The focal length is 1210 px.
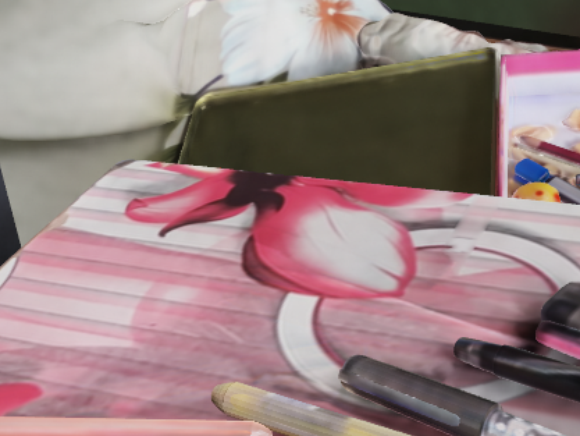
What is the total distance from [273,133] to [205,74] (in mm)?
108

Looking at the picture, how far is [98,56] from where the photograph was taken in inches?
35.13

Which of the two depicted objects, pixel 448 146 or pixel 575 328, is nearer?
pixel 575 328

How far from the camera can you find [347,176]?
79.2cm

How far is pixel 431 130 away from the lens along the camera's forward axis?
0.800m

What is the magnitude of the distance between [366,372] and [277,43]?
0.600 meters

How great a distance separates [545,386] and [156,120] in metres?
0.607

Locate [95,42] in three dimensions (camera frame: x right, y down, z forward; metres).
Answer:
(-0.144, -0.130, 0.895)

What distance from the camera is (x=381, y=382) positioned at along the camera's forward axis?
34.0cm

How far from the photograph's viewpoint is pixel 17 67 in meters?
0.873

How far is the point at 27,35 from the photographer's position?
887 mm

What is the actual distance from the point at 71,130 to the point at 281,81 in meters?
0.161

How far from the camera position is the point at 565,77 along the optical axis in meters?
0.783

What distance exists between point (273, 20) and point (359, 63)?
7.3 centimetres

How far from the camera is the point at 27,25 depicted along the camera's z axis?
35.16 inches

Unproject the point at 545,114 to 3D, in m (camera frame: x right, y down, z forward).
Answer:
(0.164, -0.066, 0.780)

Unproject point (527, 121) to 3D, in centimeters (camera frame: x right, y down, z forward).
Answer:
(15.2, -6.1, 77.8)

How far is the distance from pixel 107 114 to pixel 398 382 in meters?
0.594

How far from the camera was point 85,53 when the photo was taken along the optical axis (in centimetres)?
89.0
